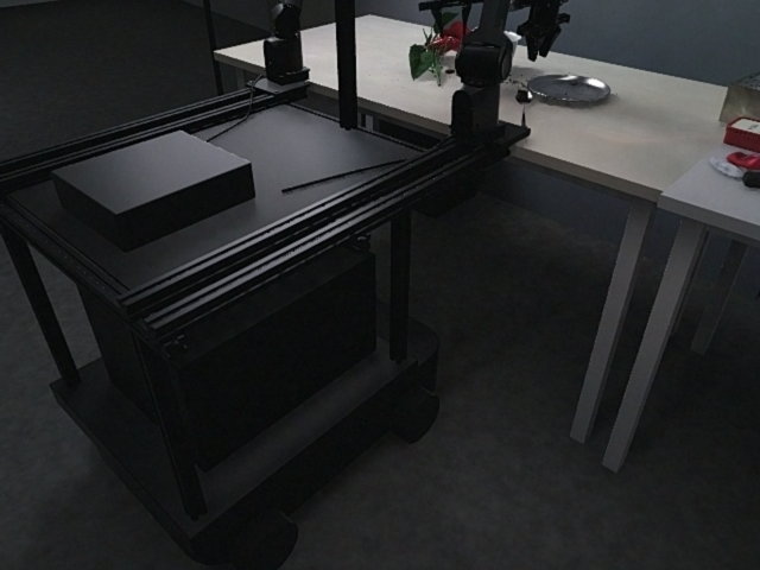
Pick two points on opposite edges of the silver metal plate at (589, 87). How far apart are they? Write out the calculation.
Real size ≈ 20.5 cm
Edges: (528, 89), (610, 89)
Apparent size = 610 - 528 = 82 px
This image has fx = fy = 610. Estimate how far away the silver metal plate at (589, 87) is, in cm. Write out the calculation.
Depth = focal length · real size / apparent size = 610 · 20.5 / 82 = 152.5 cm
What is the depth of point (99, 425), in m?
1.301
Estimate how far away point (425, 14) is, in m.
2.629
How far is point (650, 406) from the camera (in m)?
1.675
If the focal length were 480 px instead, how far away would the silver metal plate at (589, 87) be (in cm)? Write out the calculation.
Depth = focal length · real size / apparent size = 480 · 20.5 / 82 = 120.0 cm
